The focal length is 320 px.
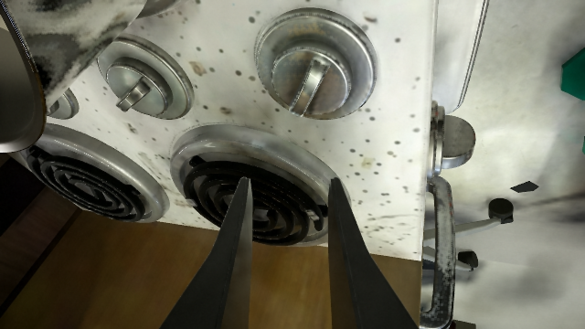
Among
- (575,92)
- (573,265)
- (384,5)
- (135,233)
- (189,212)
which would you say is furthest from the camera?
(573,265)

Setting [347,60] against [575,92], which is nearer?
[347,60]

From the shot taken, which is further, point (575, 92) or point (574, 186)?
point (574, 186)

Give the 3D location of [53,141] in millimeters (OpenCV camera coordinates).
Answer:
(-179, -17, 241)

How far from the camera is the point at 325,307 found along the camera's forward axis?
0.815ft

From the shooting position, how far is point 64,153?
0.266 meters

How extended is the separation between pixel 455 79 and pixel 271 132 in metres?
0.177

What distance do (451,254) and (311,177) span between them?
186mm

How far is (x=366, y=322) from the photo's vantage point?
7.2cm

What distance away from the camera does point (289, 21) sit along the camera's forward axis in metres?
0.121

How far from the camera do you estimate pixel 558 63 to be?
2.139ft

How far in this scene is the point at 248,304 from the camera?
108mm

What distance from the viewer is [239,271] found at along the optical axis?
0.299 ft

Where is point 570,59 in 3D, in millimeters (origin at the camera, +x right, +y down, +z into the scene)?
(548, -206, 635)

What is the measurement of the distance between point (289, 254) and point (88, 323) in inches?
7.63

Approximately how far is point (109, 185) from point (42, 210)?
0.506 ft

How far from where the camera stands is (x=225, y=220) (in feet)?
0.302
